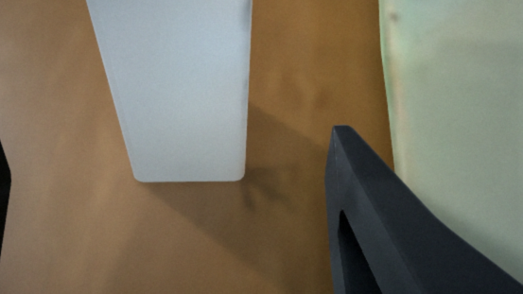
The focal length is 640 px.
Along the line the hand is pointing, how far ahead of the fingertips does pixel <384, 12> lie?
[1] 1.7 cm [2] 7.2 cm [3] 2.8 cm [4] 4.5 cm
[2]
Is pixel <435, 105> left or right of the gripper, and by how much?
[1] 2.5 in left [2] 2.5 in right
[2]
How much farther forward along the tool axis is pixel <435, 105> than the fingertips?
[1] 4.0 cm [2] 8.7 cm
[1]
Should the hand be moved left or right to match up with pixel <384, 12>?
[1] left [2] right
[2]
